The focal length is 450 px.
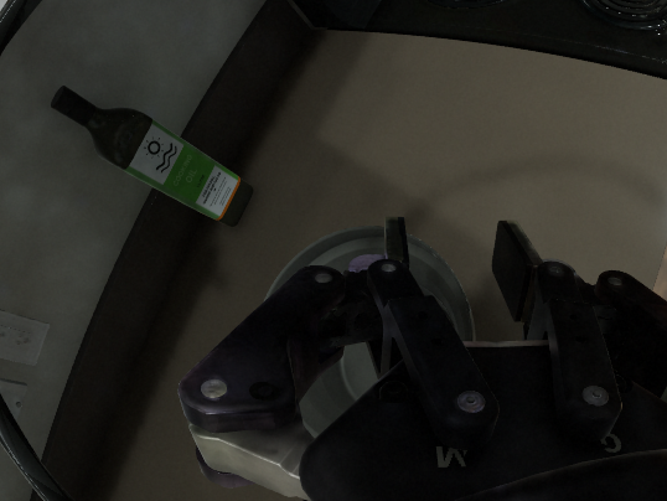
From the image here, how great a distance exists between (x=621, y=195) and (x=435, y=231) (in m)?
0.216

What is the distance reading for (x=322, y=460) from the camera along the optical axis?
0.072 m

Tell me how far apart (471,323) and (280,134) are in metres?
0.460

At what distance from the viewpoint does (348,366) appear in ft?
1.659

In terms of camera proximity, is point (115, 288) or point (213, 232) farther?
point (213, 232)

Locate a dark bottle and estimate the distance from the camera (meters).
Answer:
[203, 180], 0.588 meters

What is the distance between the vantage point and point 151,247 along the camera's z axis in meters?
0.657

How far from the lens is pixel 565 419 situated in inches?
2.88

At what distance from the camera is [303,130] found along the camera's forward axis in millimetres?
661

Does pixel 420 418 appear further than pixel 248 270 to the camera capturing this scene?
No

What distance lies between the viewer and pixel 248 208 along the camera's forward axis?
0.666 metres

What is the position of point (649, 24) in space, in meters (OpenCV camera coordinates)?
(0.410, -0.289, 0.428)

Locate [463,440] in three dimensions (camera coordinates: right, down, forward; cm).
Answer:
(2.2, 3.3, 7.1)

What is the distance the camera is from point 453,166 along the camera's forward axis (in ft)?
1.701

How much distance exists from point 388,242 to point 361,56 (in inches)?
23.21

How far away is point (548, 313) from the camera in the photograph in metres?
0.101

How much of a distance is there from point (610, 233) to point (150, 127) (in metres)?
0.533

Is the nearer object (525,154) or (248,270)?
(525,154)
